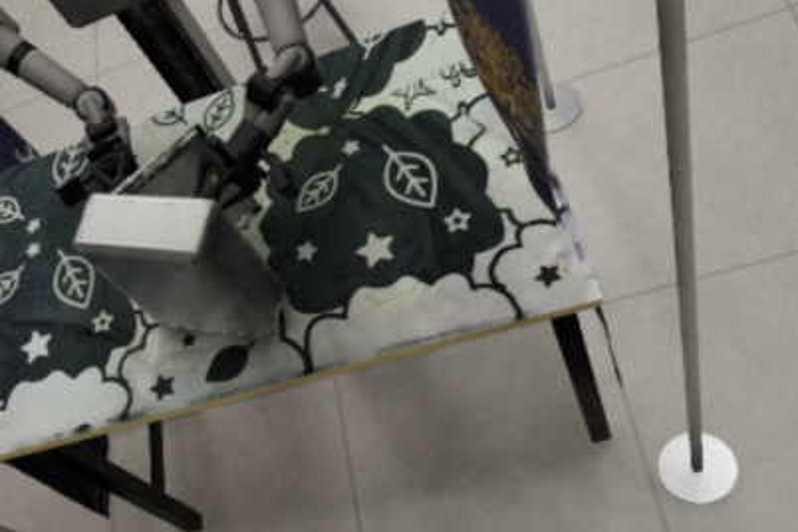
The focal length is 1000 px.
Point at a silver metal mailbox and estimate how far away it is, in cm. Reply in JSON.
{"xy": [124, 237], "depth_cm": 138.8}
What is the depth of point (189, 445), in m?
2.397
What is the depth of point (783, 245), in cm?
205.5
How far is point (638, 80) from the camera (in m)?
2.350
